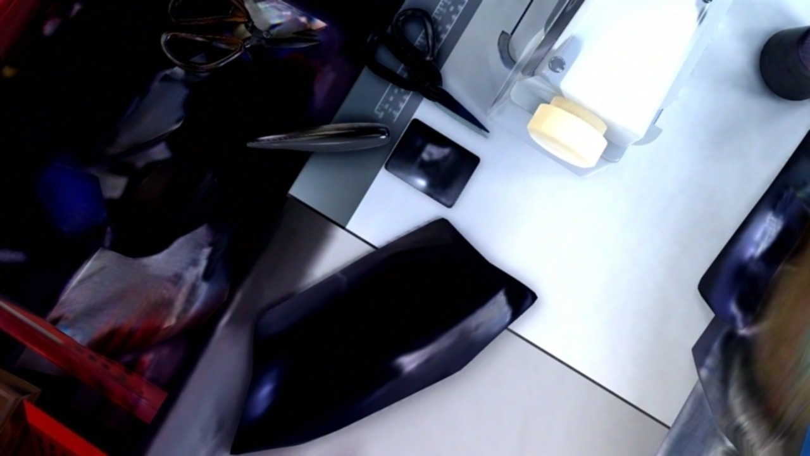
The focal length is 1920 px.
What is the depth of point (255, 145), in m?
2.005
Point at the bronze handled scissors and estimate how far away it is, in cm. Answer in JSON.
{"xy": [258, 42], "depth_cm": 231.5}
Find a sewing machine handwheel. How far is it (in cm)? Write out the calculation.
Pixel: (573, 135)
Edges: (536, 111), (602, 151)
Apparent size = sqrt((602 - 536)^2 + (151 - 111)^2) = 77 px
Physical size ≈ 7.5 cm
Distance from the camera = focal length * physical size / apparent size = 1920 * 7.5 / 77 = 187.0 cm
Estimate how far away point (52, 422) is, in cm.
218.3
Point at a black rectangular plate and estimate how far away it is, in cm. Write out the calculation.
Pixel: (427, 159)
Edges: (398, 142), (466, 184)
Apparent size = sqrt((466 - 398)^2 + (184 - 142)^2) = 80 px
Physical size ≈ 8.5 cm
Distance from the camera = focal length * physical size / apparent size = 1920 * 8.5 / 80 = 204.0 cm
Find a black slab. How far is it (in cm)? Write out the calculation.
Pixel: (347, 354)
Edges: (245, 398), (499, 268)
Apparent size = sqrt((499 - 245)^2 + (398 - 268)^2) = 285 px
Physical size ≈ 29.8 cm
Distance from the camera = focal length * physical size / apparent size = 1920 * 29.8 / 285 = 200.8 cm
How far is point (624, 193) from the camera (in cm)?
205.9
